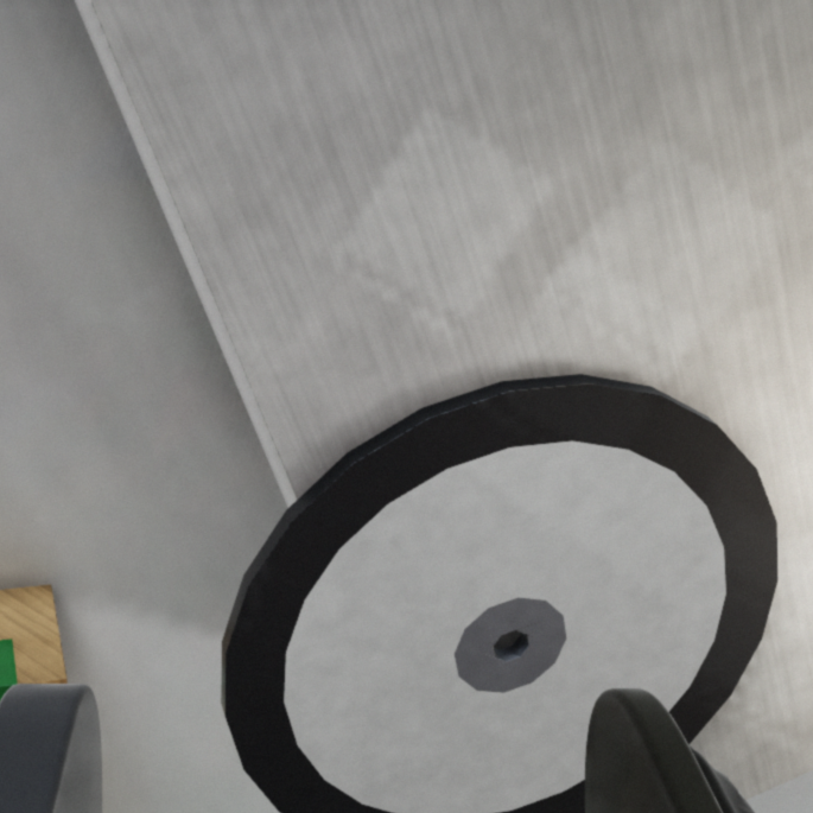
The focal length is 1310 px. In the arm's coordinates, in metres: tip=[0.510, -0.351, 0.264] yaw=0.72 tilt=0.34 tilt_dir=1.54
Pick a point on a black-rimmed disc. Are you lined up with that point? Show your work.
Black-rimmed disc: at (687, 579)
Where the gripper would land: (84, 111)
Error right in the picture ≈ 0.108 m
Error up in the picture ≈ -0.077 m
Picture right, in the arm's axes = (cos(yaw), sin(yaw)) = (cos(0.72), sin(0.72)) = (0.752, 0.659)
Picture up, in the arm's axes = (-sin(yaw), cos(yaw)) = (-0.659, 0.752)
Move = error right · picture right + error up · picture up = 0.108 · (0.752, 0.659) + (-0.077) · (-0.659, 0.752) = (0.132, 0.013) m
Target = tip + move = (0.510, -0.351) + (0.132, 0.013) = (0.642, -0.338) m
Distance to move = √(0.132² + 0.013²) = 0.133 m
Lined up (within 0.02 m)? 0.133 ≥ 0.02, so no
